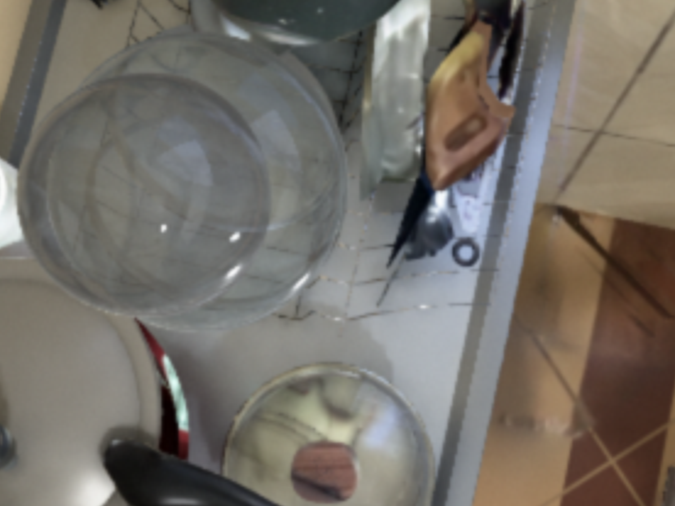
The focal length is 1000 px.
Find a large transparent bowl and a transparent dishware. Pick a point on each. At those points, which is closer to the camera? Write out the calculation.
Large transparent bowl: pixel (299, 157), depth ≈ 78.9 cm
Transparent dishware: pixel (165, 187), depth ≈ 68.7 cm
Comparison: 68.7 < 78.9
Closer: transparent dishware
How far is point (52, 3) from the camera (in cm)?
102.4
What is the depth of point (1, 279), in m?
0.82
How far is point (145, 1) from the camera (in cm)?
103.3
